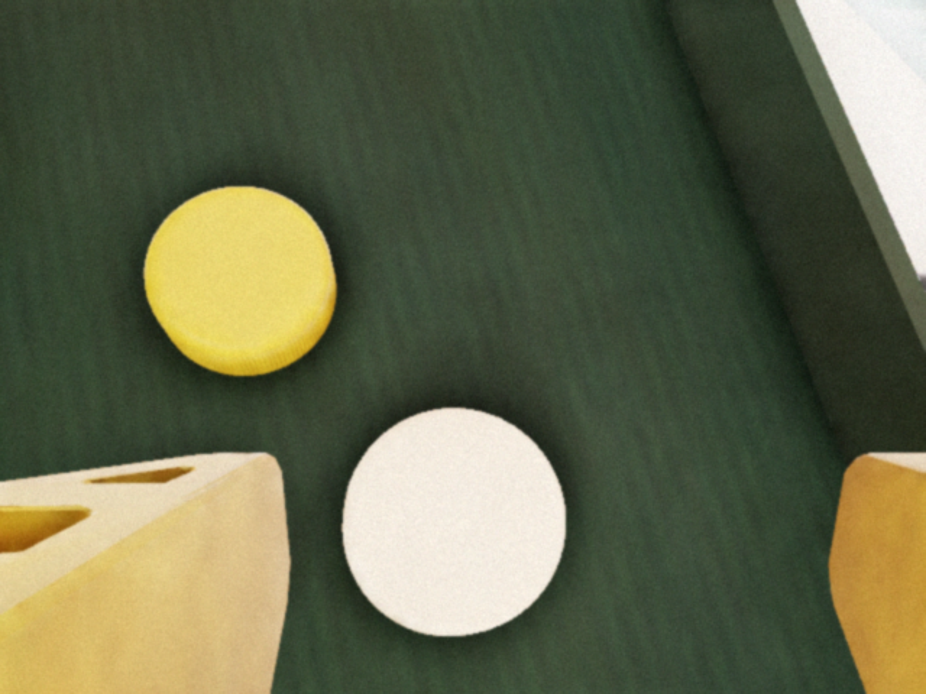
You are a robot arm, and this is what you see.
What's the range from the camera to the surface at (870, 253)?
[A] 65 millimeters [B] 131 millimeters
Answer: [B] 131 millimeters
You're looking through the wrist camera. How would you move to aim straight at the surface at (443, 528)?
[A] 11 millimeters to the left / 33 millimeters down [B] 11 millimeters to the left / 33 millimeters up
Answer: [A] 11 millimeters to the left / 33 millimeters down
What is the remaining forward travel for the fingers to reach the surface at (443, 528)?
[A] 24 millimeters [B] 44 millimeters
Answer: [B] 44 millimeters
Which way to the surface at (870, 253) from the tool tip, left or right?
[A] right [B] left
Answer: [A] right
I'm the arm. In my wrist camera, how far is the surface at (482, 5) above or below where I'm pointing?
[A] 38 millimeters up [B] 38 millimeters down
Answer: [A] 38 millimeters up
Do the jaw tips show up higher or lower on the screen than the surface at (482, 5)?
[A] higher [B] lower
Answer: [B] lower
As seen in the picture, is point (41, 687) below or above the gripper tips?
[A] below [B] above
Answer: [A] below
